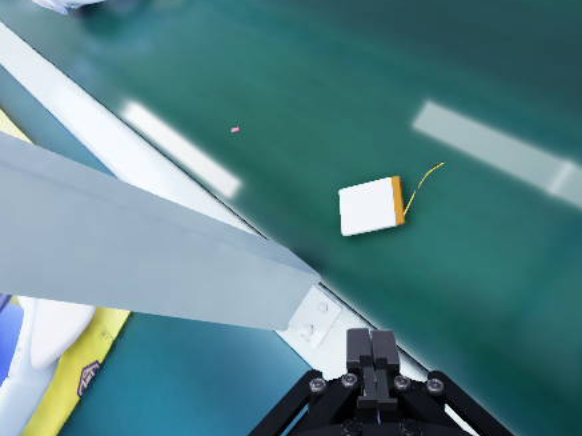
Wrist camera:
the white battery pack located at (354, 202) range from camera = 11.8 in
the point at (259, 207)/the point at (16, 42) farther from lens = The point at (16, 42)
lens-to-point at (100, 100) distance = 19.7 in
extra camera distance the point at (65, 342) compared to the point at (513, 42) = 4.0 in
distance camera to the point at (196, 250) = 8.4 in
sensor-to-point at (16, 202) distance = 6.0 in
